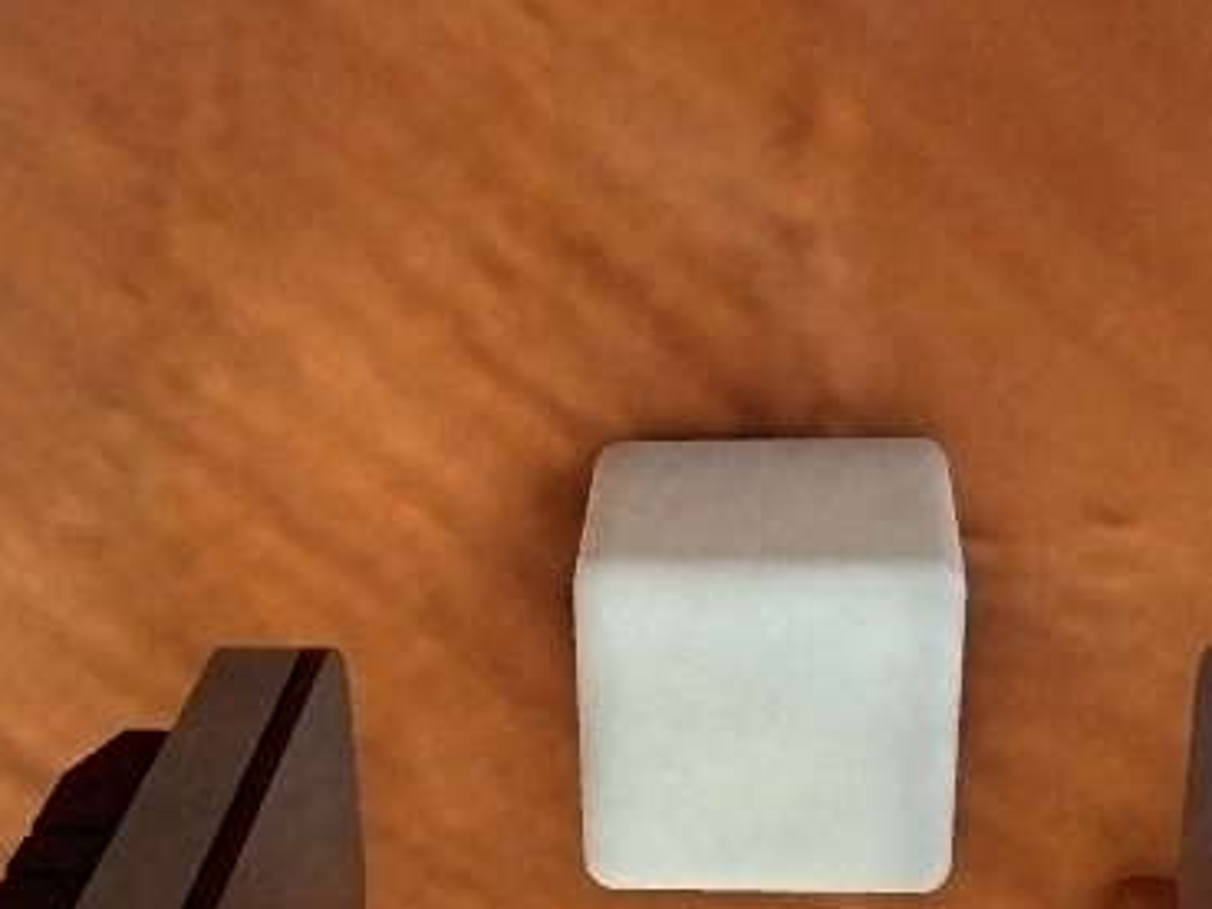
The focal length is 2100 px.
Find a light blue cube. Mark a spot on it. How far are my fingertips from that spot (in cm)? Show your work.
Where the fingertips would meet: pixel (773, 812), depth ≈ 12.6 cm
Light blue cube: pixel (811, 581), depth ≈ 13.0 cm
Forward = object depth − fingertip depth = 13.0 − 12.6 = 0.4 cm
Right of the fingertips ≈ 0.2 cm
Down from the fingertips ≈ -1.4 cm
Total distance = √(forward² + right² + down²) = √(0.4² + 0.2² + (-1.4)²) = 1.5 cm
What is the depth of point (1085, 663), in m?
0.157
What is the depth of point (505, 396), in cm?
14.9
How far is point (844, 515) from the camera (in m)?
0.136
